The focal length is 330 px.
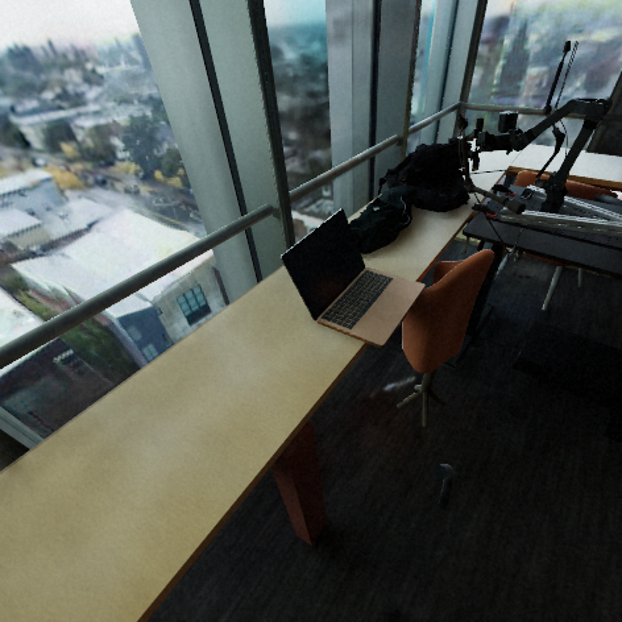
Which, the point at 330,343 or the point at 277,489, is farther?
the point at 277,489

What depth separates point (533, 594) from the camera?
93.6cm

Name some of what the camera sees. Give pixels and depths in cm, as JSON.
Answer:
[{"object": "dark clothing", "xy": [376, 218], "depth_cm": 126.0}, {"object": "laptop", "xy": [311, 266], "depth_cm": 98.5}]

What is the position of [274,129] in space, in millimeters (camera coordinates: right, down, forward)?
(-102, -533, 1082)

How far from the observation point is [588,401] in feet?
4.850

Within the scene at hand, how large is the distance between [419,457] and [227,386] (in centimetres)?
98.4

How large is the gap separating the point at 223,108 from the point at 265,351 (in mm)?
767

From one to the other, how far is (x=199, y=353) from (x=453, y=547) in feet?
3.689

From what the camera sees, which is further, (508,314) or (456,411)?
(508,314)

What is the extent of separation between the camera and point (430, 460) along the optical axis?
1.336m

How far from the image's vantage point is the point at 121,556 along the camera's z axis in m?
0.549

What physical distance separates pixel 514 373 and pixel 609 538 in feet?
2.625

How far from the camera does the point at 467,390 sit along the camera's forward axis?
1.602m

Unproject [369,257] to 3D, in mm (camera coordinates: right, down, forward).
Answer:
(224, -186, 1244)

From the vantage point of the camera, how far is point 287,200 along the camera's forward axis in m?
1.225

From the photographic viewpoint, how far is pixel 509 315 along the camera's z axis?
2016 millimetres

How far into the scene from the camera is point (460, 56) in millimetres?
2316

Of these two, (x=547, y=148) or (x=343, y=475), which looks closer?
(x=343, y=475)
